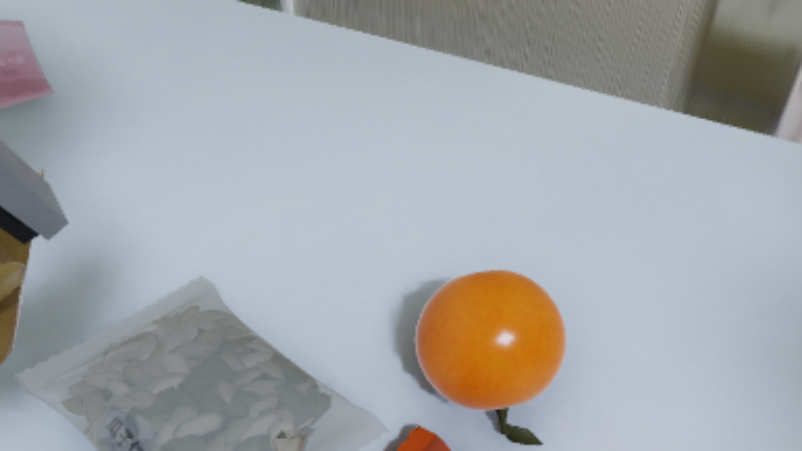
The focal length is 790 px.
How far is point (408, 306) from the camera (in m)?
0.287
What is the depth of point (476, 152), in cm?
36.0
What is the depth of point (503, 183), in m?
0.343
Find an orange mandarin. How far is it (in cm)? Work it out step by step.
Pixel: (474, 333)
Edge pixels: (416, 331), (560, 369)
Apparent size = √((560 - 416)² + (369 - 331)²) = 149 px
True size ≈ 4.4 cm
Distance = focal length · true size / apparent size = 790 · 4.4 / 149 = 23.3 cm
